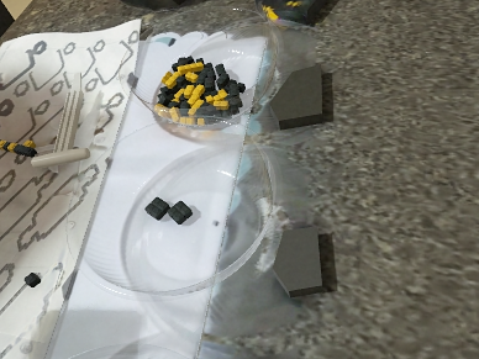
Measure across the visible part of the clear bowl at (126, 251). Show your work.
Actual size ≈ 16.5 cm
Edges: (73, 259), (276, 157)
Size in the image = √((276 - 73)² + (259 - 157)²) = 227 px
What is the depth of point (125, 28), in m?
0.512
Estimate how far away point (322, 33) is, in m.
0.481
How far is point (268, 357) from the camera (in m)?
0.280
